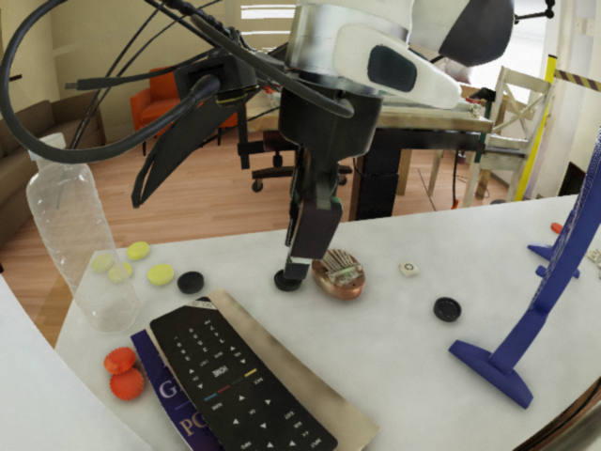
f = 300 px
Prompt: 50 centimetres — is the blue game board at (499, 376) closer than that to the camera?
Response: Yep.

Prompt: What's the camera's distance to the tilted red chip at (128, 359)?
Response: Around 22.2 centimetres.

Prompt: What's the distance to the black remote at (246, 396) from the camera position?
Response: Around 16.9 centimetres.

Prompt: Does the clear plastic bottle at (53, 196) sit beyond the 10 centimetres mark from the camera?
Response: Yep.

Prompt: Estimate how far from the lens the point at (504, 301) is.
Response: Around 29.8 centimetres.

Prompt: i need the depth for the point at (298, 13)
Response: Around 17.4 centimetres.

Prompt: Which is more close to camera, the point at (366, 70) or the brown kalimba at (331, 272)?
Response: The point at (366, 70).

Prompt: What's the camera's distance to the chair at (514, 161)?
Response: Around 131.8 centimetres.

